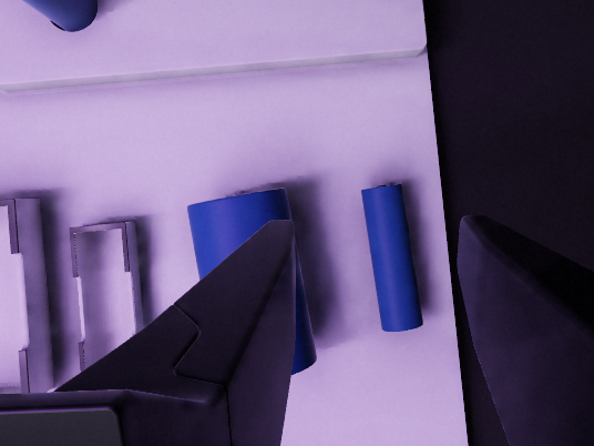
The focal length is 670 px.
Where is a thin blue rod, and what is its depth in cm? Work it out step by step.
Pixel: (399, 260)
Edges: (380, 185), (403, 331)
Span in pixels = sqrt((403 - 380)**2 + (331 - 185)**2) = 148 px
Physical span ~ 5.0 cm
Distance = focal length * physical span / span in pixels = 670 * 5.0 / 148 = 22.6 cm
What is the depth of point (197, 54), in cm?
22.6
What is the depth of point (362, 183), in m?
0.241
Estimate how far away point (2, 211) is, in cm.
23.0
